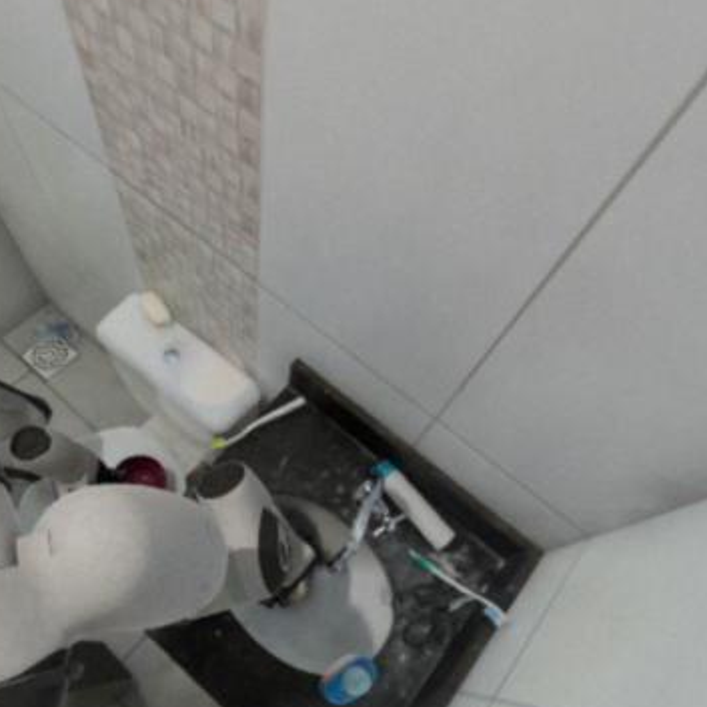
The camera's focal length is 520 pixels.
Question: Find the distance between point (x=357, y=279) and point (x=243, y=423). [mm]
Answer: I get 584 millimetres.

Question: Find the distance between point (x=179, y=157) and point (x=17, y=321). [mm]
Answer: I get 1526 millimetres.

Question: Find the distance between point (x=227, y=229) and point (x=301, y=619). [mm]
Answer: I get 662 millimetres.

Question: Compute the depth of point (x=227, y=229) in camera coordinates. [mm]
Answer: 787 millimetres from the camera.

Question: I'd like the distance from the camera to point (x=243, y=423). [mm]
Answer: The depth is 1127 millimetres.

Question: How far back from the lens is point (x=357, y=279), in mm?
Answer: 671 millimetres, roughly.

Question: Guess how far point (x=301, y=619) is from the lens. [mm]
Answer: It's 849 millimetres away.

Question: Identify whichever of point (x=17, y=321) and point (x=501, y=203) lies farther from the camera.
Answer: That would be point (x=17, y=321).

